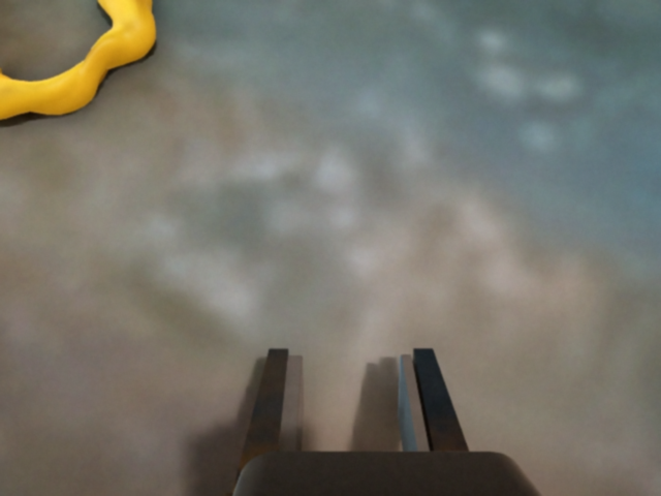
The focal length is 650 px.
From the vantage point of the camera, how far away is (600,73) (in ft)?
0.584

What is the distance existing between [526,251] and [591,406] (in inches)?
1.64

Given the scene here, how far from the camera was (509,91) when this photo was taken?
17.7cm

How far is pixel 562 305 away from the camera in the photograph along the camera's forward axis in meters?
0.166

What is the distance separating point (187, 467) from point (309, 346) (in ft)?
0.136

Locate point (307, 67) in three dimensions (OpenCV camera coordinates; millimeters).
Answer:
(-6, -49, 178)

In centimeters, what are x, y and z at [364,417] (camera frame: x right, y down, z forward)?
(0.8, 4.2, 16.0)

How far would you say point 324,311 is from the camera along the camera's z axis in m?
0.165

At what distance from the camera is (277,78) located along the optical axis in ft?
0.581

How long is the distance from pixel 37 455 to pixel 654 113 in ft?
0.599

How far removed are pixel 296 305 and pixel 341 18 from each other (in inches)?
3.19

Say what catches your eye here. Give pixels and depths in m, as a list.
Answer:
- dough ring (127, 49): 0.170 m

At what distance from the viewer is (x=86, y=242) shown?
6.61 inches

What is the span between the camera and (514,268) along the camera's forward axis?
16.7cm

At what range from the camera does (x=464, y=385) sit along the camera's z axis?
162 millimetres
